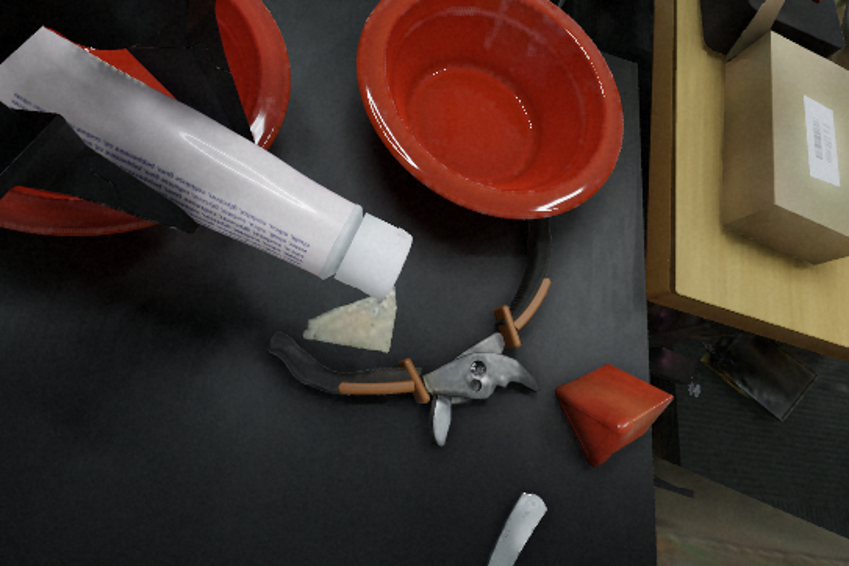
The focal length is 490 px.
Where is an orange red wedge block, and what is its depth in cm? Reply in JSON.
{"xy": [602, 399], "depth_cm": 28.2}
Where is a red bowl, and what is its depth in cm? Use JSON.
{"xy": [487, 122], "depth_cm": 35.1}
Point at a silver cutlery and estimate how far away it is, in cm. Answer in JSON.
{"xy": [532, 513], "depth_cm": 26.5}
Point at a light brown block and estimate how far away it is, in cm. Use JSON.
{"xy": [802, 132], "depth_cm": 34.3}
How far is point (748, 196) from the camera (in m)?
0.335
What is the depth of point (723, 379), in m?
1.211
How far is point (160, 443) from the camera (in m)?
0.234
